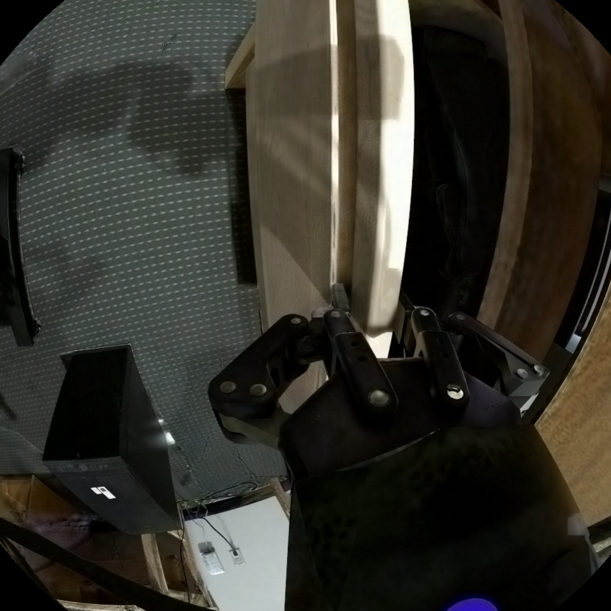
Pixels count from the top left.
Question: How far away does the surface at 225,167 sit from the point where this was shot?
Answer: 69.8 cm.

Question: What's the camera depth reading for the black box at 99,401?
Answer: 55.3 cm.

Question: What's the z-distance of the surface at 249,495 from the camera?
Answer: 152.0 cm.

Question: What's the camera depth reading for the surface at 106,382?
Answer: 61.9 cm.

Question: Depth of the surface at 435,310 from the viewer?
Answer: 33.2 cm.

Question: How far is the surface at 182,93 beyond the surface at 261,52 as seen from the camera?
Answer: 35.9 cm.

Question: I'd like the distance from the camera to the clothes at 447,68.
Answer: 17.9 cm.

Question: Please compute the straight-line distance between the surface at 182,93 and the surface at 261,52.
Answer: 58.7 cm.

